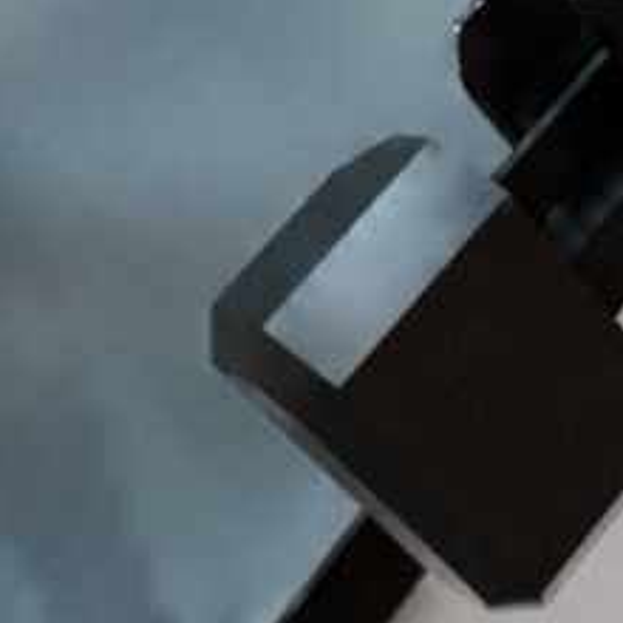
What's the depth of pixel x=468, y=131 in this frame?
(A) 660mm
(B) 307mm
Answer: B
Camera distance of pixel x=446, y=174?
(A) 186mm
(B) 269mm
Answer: A
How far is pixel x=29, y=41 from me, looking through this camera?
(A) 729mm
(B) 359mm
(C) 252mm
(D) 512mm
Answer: B
